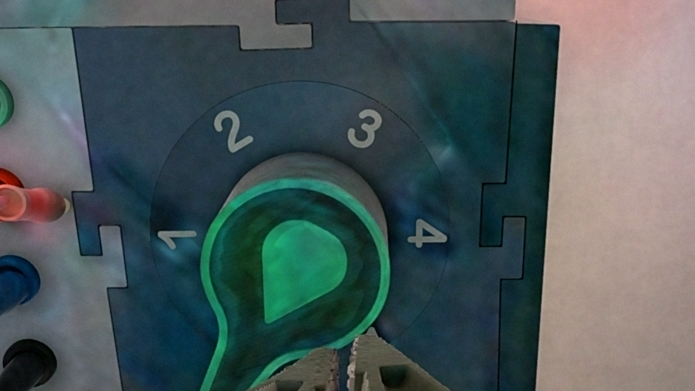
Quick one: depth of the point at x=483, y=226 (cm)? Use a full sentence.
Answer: The point at x=483, y=226 lies at roughly 15.8cm from the camera.
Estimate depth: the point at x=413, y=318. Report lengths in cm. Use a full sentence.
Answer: Measured from the camera, the point at x=413, y=318 is 16.6cm away.
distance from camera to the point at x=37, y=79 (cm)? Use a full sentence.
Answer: From the look of it, the point at x=37, y=79 is 14.9cm from the camera.
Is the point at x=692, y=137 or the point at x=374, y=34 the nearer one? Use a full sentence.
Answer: Checking the point at x=692, y=137 against the point at x=374, y=34, the one with less depth is the point at x=374, y=34.
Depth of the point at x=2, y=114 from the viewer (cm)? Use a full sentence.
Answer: From the look of it, the point at x=2, y=114 is 15.0cm from the camera.
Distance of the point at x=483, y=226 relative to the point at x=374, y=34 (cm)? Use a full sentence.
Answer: From the point at x=374, y=34 to the point at x=483, y=226 it is 5.4cm.
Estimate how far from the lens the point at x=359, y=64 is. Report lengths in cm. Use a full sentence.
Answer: Relative to the camera, the point at x=359, y=64 sits at a depth of 14.6cm.
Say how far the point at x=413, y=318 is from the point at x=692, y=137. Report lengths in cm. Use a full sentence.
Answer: The distance separating the point at x=413, y=318 and the point at x=692, y=137 is roughly 13.7cm.
